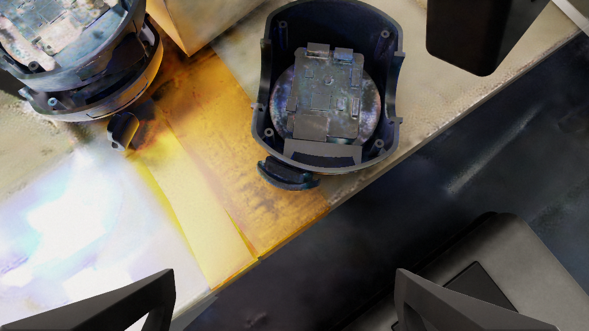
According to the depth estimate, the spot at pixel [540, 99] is one hundred eleven centimetres from the camera.
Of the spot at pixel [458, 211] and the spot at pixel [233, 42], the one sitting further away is the spot at pixel [458, 211].
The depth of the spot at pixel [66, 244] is twenty-five centimetres.
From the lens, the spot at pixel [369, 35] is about twenty-seven centimetres away.
